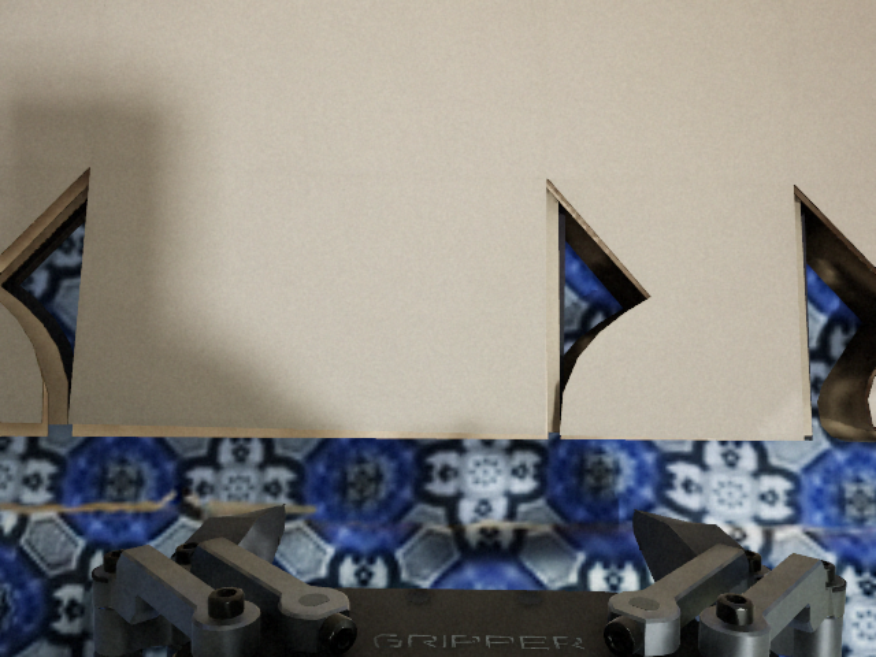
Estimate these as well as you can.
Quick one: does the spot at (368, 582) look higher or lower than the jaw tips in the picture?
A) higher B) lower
B)

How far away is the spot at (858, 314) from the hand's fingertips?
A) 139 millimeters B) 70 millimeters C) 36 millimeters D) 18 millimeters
A)

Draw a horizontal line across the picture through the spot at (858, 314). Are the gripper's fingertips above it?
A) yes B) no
B)

